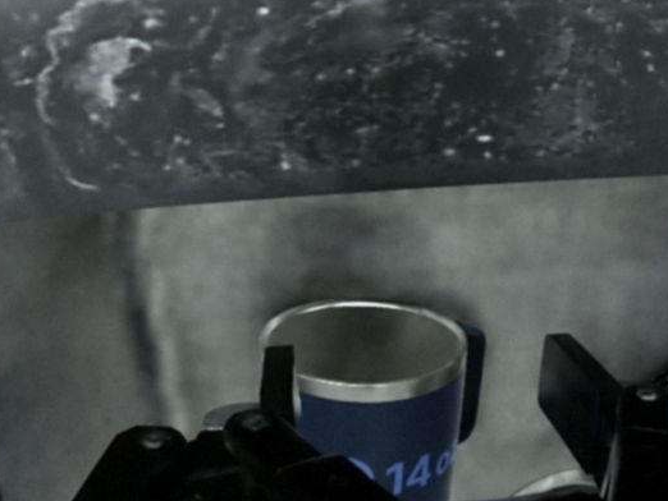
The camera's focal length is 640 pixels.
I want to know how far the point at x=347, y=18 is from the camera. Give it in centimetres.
Roughly 14.3 cm.
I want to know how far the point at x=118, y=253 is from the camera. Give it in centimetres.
Roughly 29.3 cm.
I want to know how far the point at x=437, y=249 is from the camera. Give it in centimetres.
Roughly 31.2 cm.
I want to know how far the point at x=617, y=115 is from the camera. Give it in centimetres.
Roughly 15.3 cm.
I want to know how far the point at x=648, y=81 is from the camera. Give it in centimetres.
Roughly 15.0 cm.
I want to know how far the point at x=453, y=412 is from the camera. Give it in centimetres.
Roughly 25.6 cm.
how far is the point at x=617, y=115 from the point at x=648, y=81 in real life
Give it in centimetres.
Roughly 1.3 cm.
